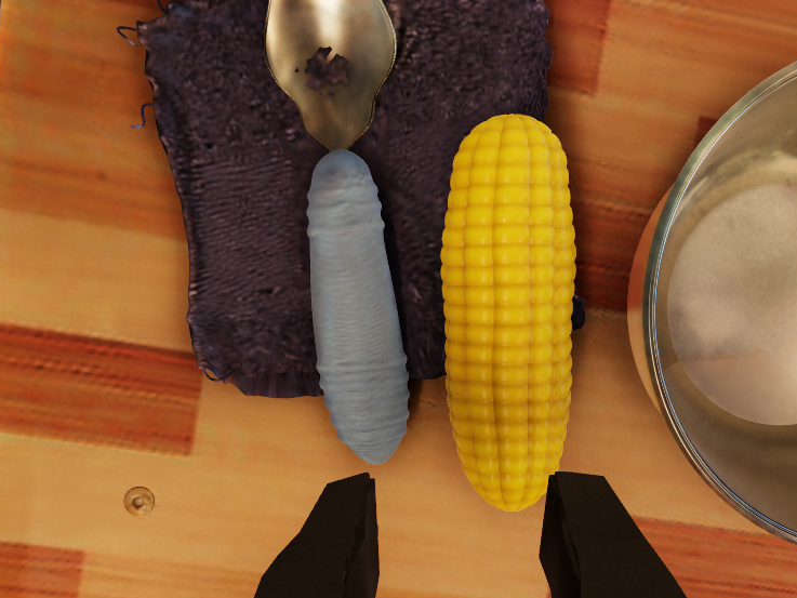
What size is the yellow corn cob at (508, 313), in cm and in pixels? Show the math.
True size ≈ 9.4 cm
Opposite edges: (508, 114), (508, 511)
Size in the image = 511 − 114 = 397 px
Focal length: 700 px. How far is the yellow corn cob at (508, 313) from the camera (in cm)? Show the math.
Distance = focal length × true size / size in the image = 700 × 9.4 / 397 = 16.6 cm
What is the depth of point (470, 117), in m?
0.187
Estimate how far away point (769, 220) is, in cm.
20.3
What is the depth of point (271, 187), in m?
0.184
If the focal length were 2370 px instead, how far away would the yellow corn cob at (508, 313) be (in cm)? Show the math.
Distance = focal length × true size / size in the image = 2370 × 9.4 / 397 = 56.1 cm
